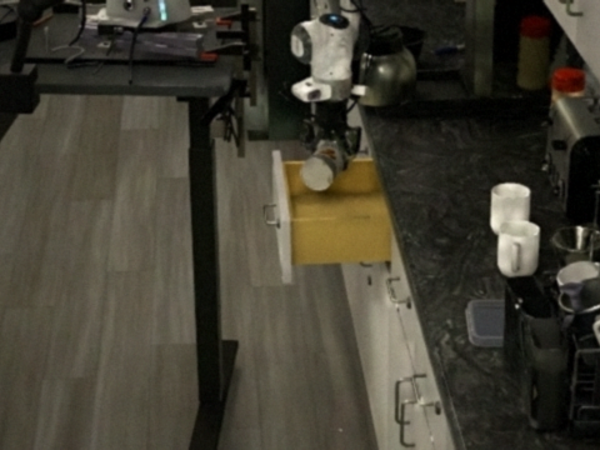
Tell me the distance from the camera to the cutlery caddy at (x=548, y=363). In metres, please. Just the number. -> 2.49
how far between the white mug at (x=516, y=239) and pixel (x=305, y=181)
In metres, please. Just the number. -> 0.70
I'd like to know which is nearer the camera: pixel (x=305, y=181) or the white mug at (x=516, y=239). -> white mug at (x=516, y=239)
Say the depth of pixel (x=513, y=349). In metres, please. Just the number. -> 2.69
